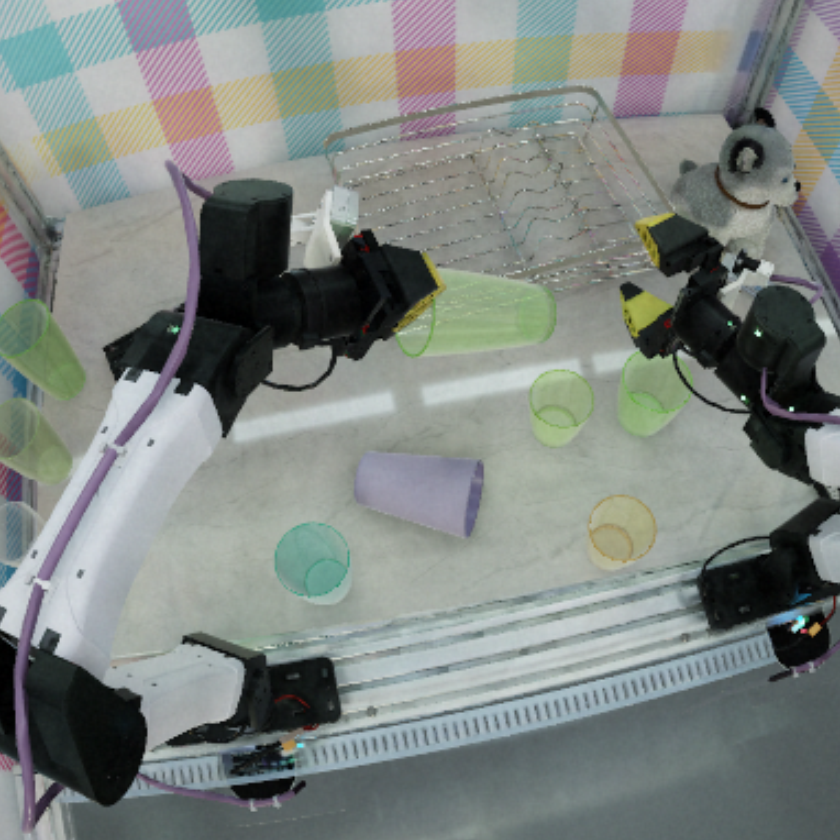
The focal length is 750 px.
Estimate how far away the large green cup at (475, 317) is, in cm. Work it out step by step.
Actual size ≈ 7.2 cm
Edge pixels: (472, 272), (478, 351)
Size in pixels = √((478 - 472)² + (351 - 272)²) = 79 px
Depth = focal length × actual size / size in pixels = 750 × 7.2 / 79 = 68.4 cm
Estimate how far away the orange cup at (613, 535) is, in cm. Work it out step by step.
Actual size ≈ 8.3 cm
Edge pixels: (589, 560), (644, 505)
Size in pixels = √((644 - 589)² + (560 - 505)²) = 78 px
Depth = focal length × actual size / size in pixels = 750 × 8.3 / 78 = 79.8 cm
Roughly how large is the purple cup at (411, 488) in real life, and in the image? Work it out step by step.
Actual size ≈ 14.9 cm
Edge pixels: (354, 479), (481, 500)
Size in pixels = √((481 - 354)² + (500 - 479)²) = 129 px
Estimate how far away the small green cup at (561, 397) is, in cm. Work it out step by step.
Actual size ≈ 8.7 cm
Edge pixels: (561, 369), (561, 445)
Size in pixels = 445 - 369 = 76 px
Depth = focal length × actual size / size in pixels = 750 × 8.7 / 76 = 85.9 cm
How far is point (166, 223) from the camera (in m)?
1.000
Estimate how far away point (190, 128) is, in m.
0.953
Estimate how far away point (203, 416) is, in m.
0.423
